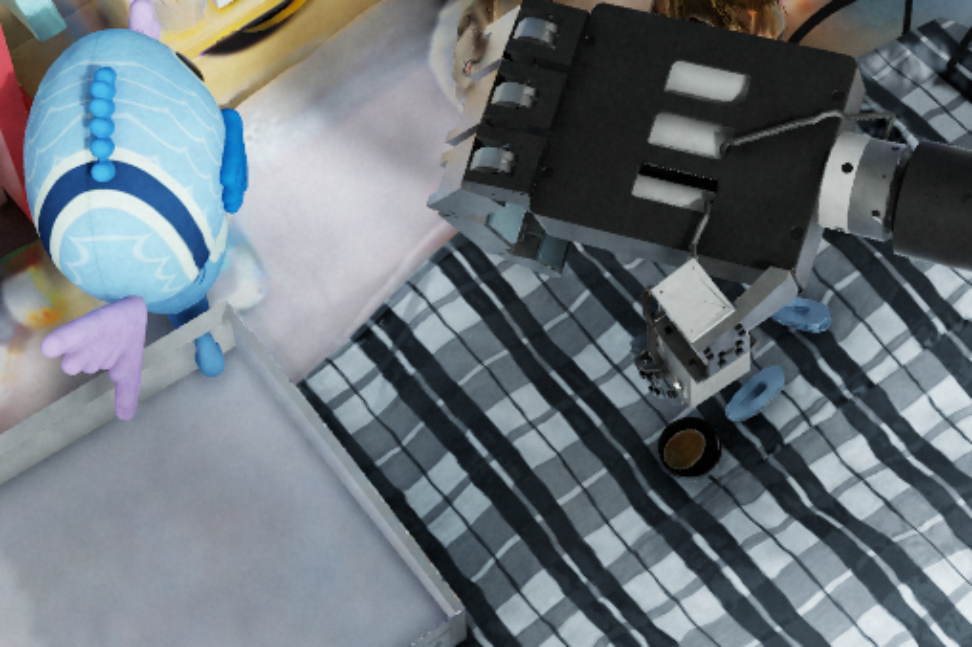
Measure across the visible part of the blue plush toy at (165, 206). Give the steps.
True span ≈ 10.5 cm
Edges: (32, 219), (242, 199)
Span in the image = √((242 - 32)² + (219 - 199)²) = 211 px
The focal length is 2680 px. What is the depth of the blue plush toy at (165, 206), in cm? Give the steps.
Depth = focal length × true span / span in the image = 2680 × 10.5 / 211 = 133.4 cm
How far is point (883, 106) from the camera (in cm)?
147.3
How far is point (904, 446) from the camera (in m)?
1.390
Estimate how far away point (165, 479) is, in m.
1.399
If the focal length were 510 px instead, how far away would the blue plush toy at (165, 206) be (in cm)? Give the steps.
Depth = focal length × true span / span in the image = 510 × 10.5 / 211 = 25.4 cm
